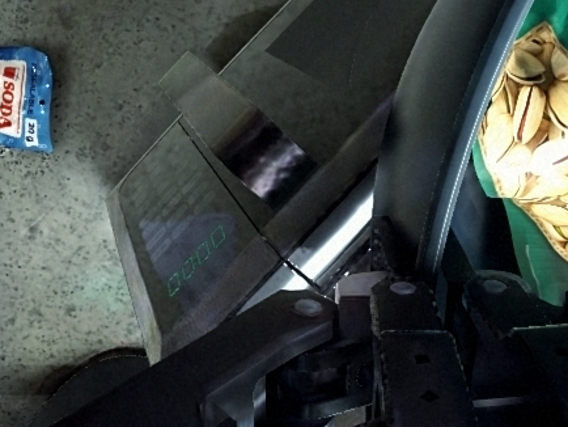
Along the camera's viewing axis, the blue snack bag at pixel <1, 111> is 50.4 centimeters out.
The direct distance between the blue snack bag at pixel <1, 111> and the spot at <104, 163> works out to 9.6 centimeters.
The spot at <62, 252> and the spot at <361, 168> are 34.7 centimeters apart.
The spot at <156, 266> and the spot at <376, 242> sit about 24.3 centimeters from each other.
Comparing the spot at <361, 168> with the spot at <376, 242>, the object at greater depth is the spot at <361, 168>.
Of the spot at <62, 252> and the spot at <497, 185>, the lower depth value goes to the spot at <497, 185>.
